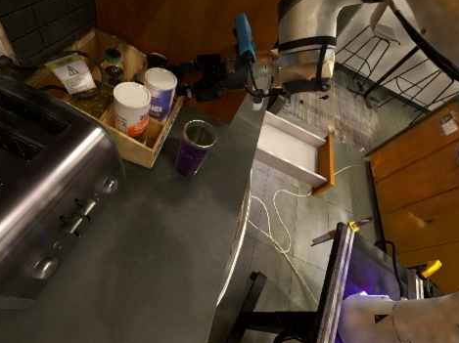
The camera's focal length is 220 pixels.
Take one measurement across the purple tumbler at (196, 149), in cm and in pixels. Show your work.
Physical size ≈ 7.2 cm
Edge pixels: (180, 141), (207, 155)
Size in the image = √((207 − 180)² + (155 − 141)²) = 30 px
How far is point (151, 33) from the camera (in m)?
0.623
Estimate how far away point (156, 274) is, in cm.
48.0
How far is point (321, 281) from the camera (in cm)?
152.7
